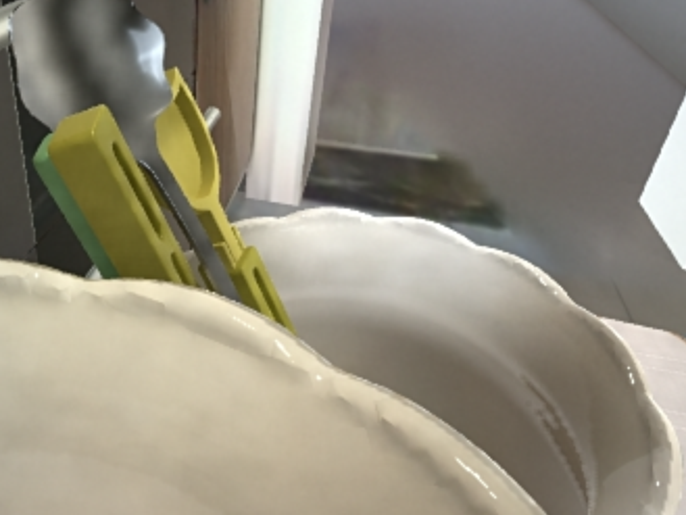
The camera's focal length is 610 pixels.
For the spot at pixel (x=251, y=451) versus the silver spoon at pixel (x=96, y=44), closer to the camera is the spot at pixel (x=251, y=451).
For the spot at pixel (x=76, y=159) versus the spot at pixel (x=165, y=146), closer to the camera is the spot at pixel (x=76, y=159).
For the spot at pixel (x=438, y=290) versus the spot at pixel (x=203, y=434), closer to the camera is the spot at pixel (x=203, y=434).
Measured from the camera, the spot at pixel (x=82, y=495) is 6.0 centimeters away.
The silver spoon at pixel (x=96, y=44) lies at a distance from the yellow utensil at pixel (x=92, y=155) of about 2.6 centimeters.
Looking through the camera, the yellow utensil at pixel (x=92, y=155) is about 6.5 centimeters away.
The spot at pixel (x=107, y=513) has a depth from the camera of 6.2 centimeters.
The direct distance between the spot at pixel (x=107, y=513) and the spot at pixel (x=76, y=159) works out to 3.7 centimeters.
